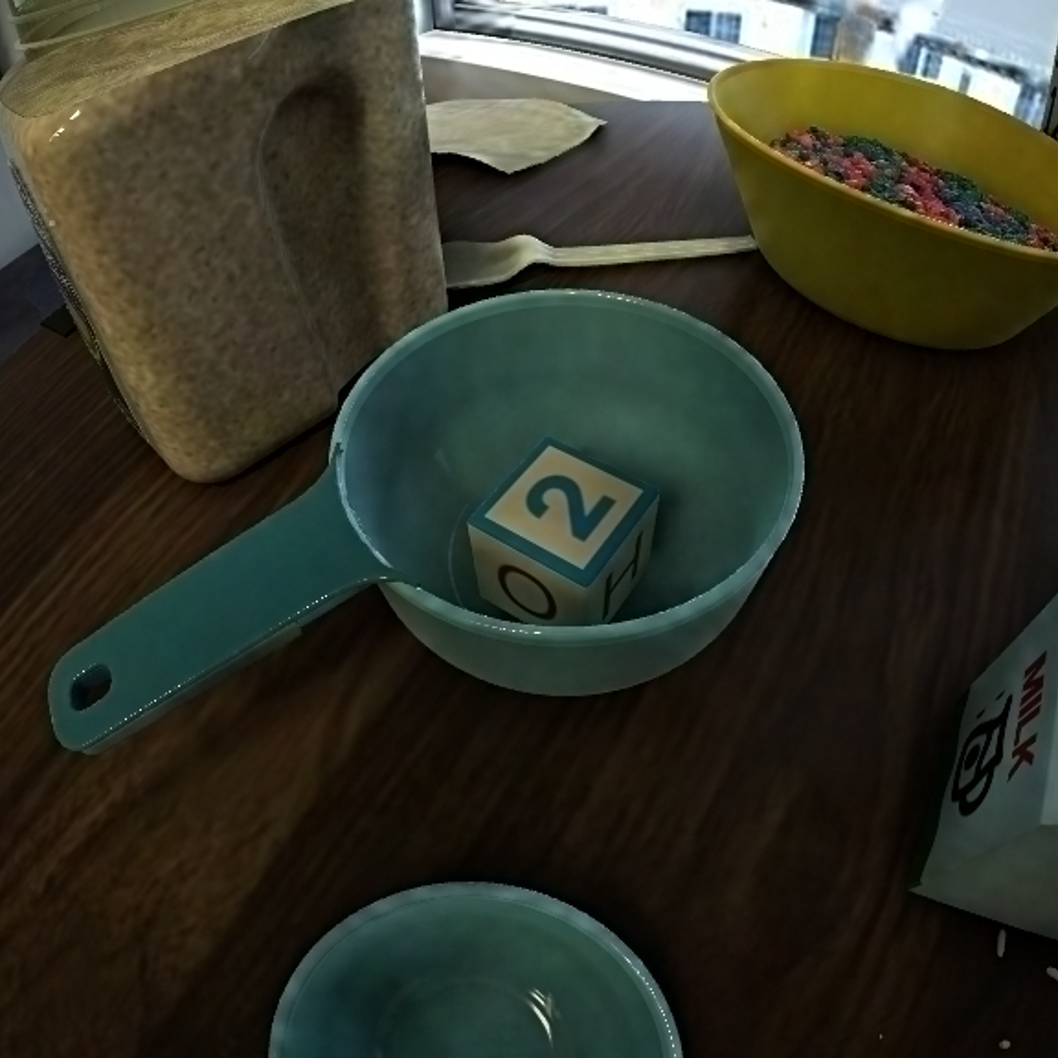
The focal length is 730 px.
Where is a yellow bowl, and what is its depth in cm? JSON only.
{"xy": [814, 215], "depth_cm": 20.6}
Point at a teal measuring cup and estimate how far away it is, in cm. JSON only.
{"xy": [700, 450], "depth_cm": 17.3}
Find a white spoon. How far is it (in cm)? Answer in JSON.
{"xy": [496, 256], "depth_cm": 26.8}
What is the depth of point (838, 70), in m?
0.278
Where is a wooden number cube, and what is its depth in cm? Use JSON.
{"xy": [540, 542], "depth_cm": 14.8}
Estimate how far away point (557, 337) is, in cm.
17.1
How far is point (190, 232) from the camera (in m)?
0.143
